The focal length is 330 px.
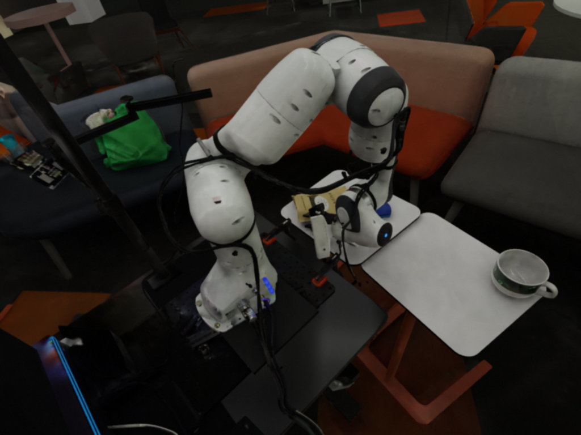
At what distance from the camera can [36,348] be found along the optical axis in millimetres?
720

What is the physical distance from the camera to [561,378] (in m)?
1.30

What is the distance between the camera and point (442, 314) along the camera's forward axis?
0.91 m

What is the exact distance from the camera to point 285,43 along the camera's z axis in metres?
2.15

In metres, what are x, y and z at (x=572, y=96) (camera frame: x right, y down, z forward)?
(1.270, -0.547, 1.474)

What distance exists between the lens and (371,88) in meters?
0.51

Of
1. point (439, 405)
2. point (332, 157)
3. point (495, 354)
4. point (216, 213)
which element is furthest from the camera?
point (332, 157)

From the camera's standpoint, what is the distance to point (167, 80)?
80.15 inches

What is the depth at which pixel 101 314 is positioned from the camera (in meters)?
0.91

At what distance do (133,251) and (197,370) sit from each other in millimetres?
1581

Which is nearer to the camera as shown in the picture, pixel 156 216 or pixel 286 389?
pixel 286 389

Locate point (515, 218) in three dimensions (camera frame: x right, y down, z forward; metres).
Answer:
(0.972, 0.006, 1.415)

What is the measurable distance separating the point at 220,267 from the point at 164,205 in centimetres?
180.8

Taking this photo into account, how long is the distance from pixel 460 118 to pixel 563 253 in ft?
2.92

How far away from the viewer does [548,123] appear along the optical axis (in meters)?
1.59

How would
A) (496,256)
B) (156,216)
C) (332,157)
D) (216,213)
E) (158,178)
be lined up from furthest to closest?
(332,157)
(156,216)
(158,178)
(496,256)
(216,213)

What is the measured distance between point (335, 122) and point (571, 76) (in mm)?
1124

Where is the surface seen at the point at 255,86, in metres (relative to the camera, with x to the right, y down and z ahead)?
(-0.239, -0.883, 2.211)

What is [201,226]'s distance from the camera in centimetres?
54.3

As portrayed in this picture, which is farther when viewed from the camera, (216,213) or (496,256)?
(496,256)

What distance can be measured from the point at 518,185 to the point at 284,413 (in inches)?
54.90

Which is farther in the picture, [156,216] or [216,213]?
[156,216]

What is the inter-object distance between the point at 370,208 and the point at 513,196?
0.92 m
